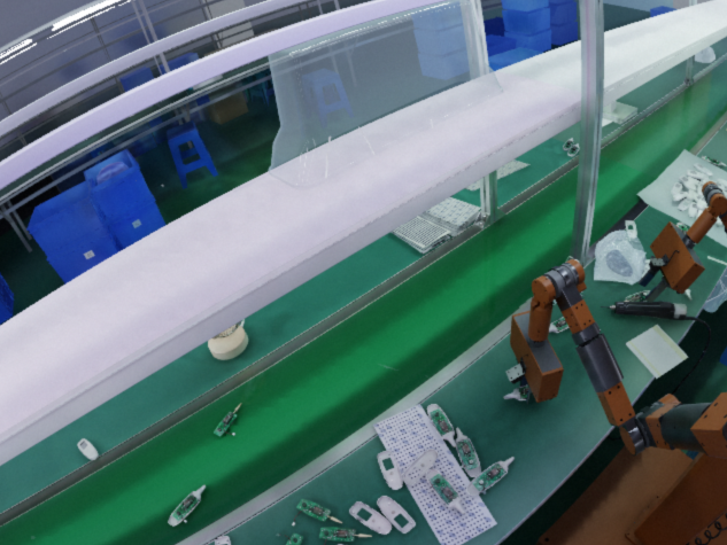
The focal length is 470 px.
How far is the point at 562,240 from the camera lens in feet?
4.49

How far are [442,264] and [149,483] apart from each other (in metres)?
0.99

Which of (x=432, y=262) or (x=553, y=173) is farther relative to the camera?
(x=553, y=173)

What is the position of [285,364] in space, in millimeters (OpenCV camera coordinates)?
(-198, 235, 1178)

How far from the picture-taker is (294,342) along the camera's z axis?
1.23 meters

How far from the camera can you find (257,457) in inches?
38.38

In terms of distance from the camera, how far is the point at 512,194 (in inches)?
62.89

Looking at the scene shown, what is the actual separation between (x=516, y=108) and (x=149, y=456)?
1.18m

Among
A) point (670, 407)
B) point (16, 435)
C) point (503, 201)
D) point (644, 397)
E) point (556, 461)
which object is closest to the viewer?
point (16, 435)

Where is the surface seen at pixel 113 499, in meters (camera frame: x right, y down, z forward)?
(-0.581, 0.541, 0.913)

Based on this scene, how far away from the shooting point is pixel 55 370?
579mm

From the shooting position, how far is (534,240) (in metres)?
1.39

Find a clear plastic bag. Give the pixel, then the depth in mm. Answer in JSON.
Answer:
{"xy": [627, 257], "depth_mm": 1171}

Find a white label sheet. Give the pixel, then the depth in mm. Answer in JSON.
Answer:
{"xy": [446, 523], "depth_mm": 798}

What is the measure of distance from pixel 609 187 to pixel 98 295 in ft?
5.30

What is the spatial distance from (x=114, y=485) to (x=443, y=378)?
83.7 centimetres

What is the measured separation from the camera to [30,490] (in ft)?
3.08

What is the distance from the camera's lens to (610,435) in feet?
5.29

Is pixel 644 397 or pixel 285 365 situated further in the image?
pixel 644 397
